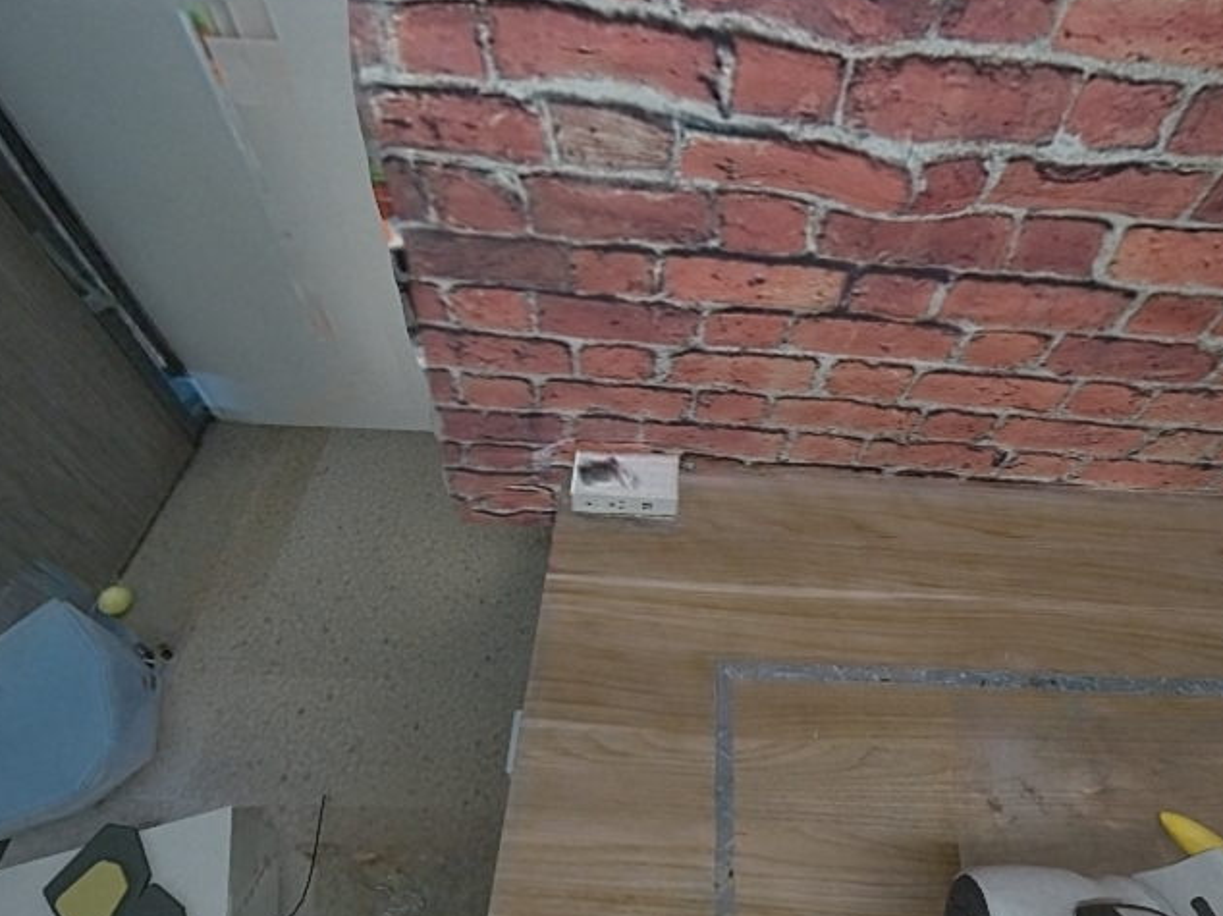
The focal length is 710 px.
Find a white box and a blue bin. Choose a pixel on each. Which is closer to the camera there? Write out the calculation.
White box: at (654, 477), depth ≈ 93.0 cm
Blue bin: at (14, 772), depth ≈ 114.9 cm
Depths: 93.0 < 114.9
Closer to the camera: white box
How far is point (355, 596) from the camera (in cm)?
176.1
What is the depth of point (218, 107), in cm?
135.0
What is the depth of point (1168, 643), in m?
0.86
